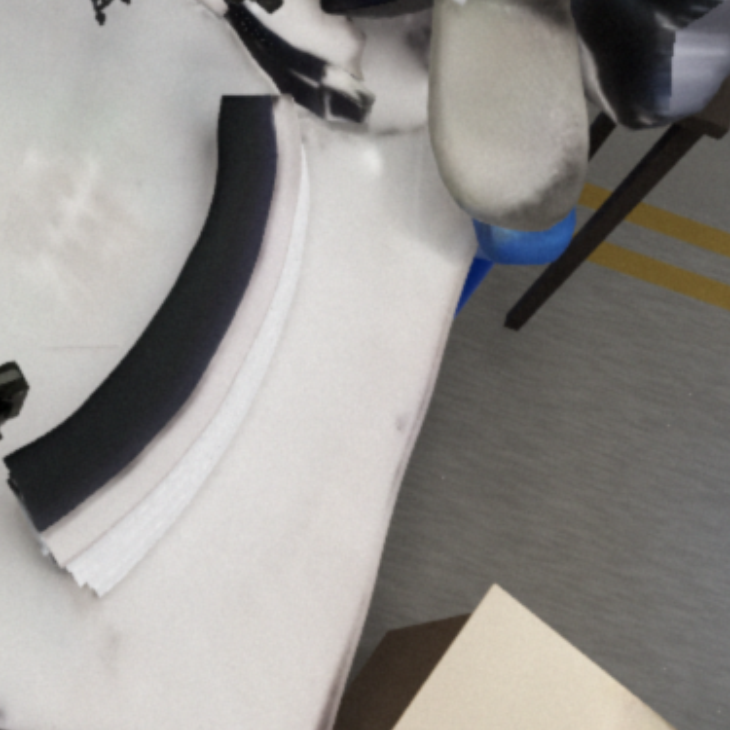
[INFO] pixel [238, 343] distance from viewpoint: 929 millimeters.
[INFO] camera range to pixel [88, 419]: 863 millimeters.
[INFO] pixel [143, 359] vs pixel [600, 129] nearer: Pixel [143, 359].
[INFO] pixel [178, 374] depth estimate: 900 millimeters.
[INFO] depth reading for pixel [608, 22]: 983 millimeters.
